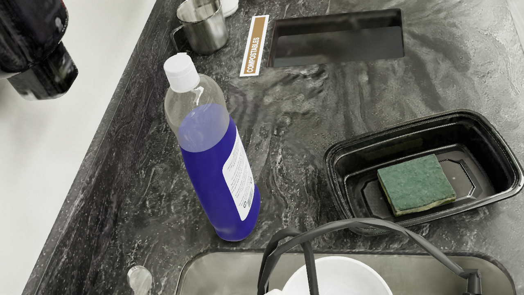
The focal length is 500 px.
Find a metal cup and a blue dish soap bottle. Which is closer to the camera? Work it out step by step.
Metal cup: at (194, 15), depth ≈ 96.7 cm
Blue dish soap bottle: at (207, 116), depth ≈ 51.0 cm
Depths: 51.0 < 96.7
Closer: blue dish soap bottle
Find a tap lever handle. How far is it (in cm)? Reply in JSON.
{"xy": [138, 277], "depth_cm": 54.7}
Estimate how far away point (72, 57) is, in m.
0.659
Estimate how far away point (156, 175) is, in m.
0.773
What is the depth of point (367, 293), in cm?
52.1
